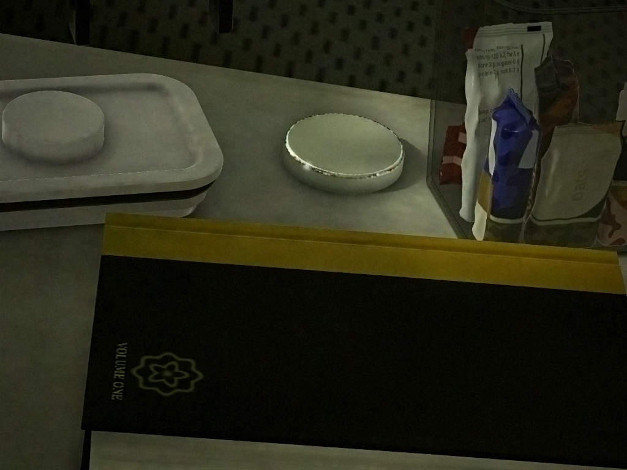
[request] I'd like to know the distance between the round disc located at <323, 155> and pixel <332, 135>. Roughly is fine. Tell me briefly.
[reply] About 2 cm apart.
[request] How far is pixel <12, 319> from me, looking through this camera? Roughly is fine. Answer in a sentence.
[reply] Pixel <12, 319> sits about 103 cm away.
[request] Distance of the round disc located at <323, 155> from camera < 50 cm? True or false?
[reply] False.
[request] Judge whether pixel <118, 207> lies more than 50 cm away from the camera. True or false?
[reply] True.
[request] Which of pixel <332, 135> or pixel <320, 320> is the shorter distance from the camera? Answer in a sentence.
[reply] Pixel <320, 320> is closer.
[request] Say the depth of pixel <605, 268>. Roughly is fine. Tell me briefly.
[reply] 103 cm, roughly.
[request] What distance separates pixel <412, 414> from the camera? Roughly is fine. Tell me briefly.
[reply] Roughly 93 cm from the viewpoint.
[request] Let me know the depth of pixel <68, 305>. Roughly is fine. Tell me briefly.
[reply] Roughly 105 cm.
